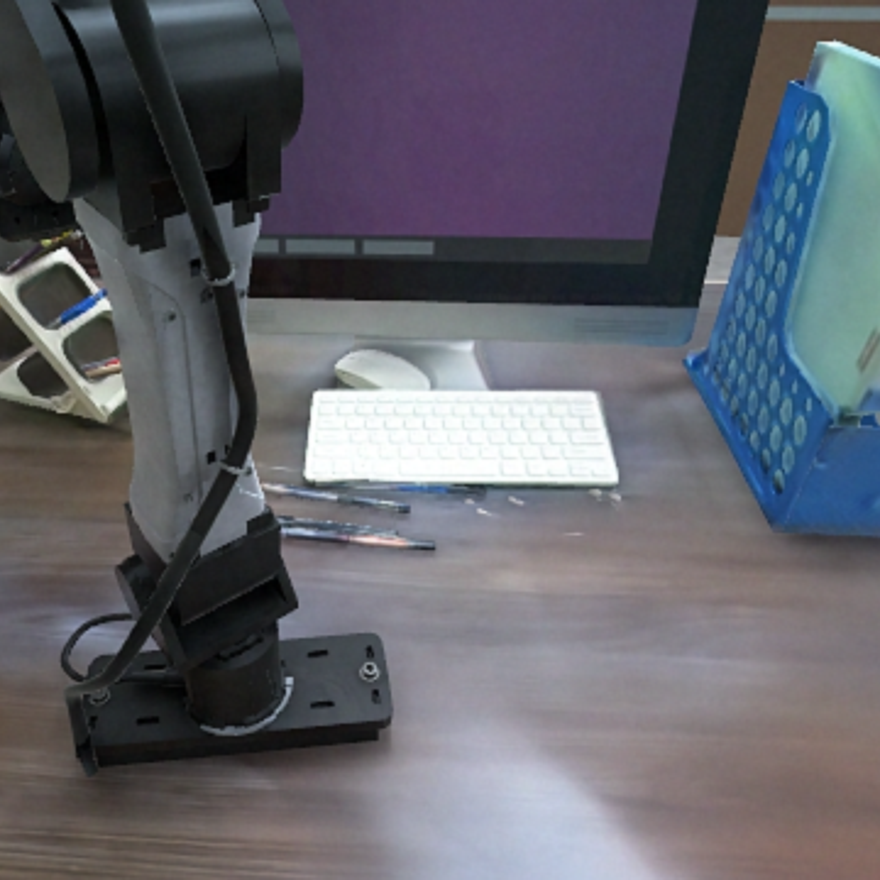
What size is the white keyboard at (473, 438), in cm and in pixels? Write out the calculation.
Physical span ≈ 28.9 cm
Endpoints: (308, 438), (610, 438)
Span in pixels = 610 - 308 = 302 px
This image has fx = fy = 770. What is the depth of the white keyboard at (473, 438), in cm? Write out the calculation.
Depth = focal length × physical span / span in pixels = 770 × 28.9 / 302 = 73.7 cm
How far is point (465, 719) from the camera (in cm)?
51.0
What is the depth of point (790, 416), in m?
0.656
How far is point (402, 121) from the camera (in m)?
0.685
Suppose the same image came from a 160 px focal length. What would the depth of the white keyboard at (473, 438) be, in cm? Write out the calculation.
Depth = focal length × physical span / span in pixels = 160 × 28.9 / 302 = 15.3 cm
